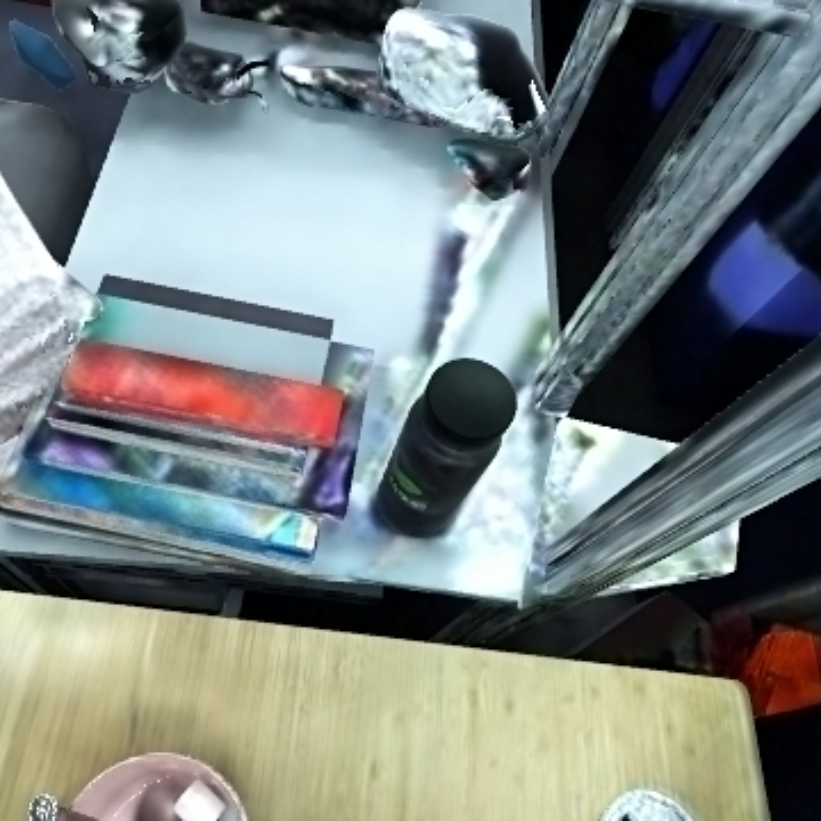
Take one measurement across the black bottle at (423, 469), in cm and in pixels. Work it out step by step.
True span ≈ 7.4 cm
Edge pixels: (392, 451), (467, 495)
Apparent span = √((467 - 392)² + (495 - 451)²) = 87 px
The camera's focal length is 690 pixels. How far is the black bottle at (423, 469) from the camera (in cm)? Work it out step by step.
Distance from the camera = focal length × true span / apparent span = 690 × 7.4 / 87 = 58.7 cm
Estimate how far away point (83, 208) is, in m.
0.936
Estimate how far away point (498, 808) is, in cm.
53.9
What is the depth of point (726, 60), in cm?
144.0
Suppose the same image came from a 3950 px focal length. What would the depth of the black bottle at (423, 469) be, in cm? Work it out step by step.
Distance from the camera = focal length × true span / apparent span = 3950 × 7.4 / 87 = 336.0 cm
